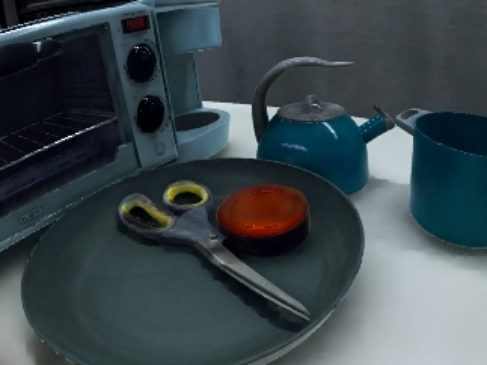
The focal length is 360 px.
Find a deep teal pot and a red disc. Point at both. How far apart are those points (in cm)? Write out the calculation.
Deep teal pot: pixel (450, 186), depth ~ 22.7 cm
Red disc: pixel (255, 223), depth ~ 26.5 cm
Gap across the image ~ 14.4 cm
Depth gap = 26.5 - 22.7 = 3.8 cm
Distance = sqrt(gap across the image**2 + depth gap**2) = sqrt(14.4**2 + 3.8**2) = 14.9 cm
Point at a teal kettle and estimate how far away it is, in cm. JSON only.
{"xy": [281, 138], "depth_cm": 33.0}
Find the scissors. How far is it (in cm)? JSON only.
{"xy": [192, 228], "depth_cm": 28.5}
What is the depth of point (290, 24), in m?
0.826
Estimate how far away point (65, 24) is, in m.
0.257
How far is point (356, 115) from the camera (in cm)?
83.0
